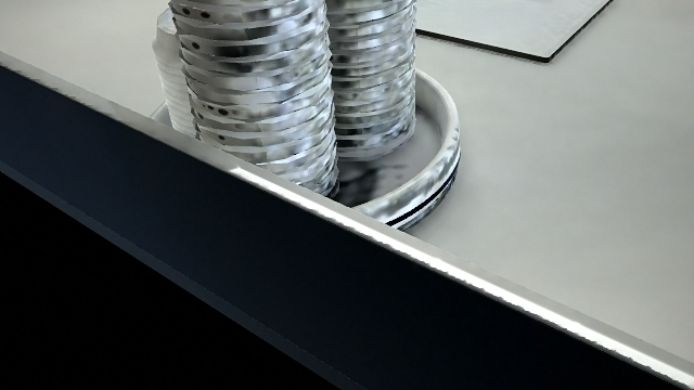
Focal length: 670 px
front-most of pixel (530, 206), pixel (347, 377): pixel (347, 377)
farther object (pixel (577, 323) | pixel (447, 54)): pixel (447, 54)
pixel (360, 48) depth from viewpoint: 429 mm
